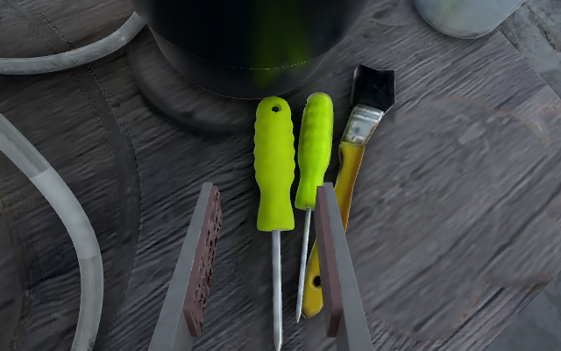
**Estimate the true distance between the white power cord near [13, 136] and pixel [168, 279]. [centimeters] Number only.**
10.3

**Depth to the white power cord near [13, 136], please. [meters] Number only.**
0.123

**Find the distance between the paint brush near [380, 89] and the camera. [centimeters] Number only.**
22.9

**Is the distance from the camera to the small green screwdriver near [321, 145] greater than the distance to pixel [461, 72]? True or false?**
False.

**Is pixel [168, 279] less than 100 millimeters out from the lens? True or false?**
False.

